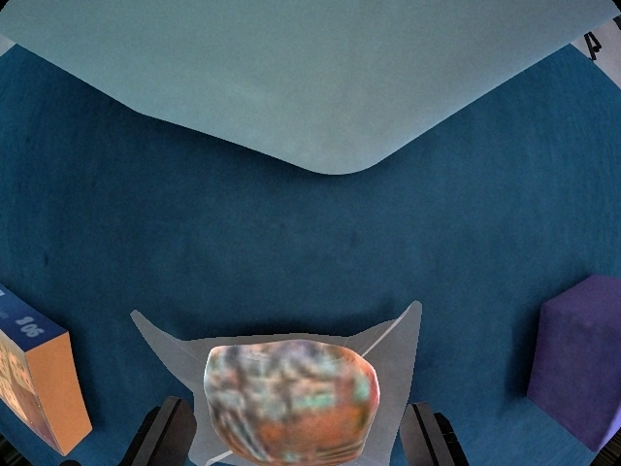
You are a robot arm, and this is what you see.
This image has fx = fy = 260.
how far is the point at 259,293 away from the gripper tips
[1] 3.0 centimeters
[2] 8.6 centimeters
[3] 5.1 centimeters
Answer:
[3] 5.1 centimeters
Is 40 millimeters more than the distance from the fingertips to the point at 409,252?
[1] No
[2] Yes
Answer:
[1] No
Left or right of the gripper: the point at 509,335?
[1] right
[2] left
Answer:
[1] right
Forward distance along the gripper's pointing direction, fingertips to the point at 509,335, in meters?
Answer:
0.021 meters.
